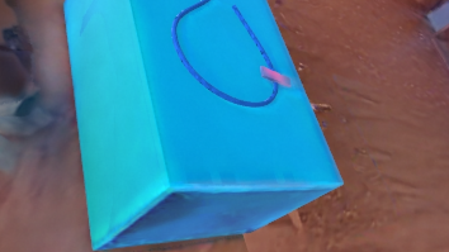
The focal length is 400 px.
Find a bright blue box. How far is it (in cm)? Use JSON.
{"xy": [137, 134], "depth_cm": 34.1}
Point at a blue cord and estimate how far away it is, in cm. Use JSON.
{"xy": [279, 80], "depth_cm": 43.6}
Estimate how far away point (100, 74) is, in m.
0.42
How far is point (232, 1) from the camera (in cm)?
47.8
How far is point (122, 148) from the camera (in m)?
0.36
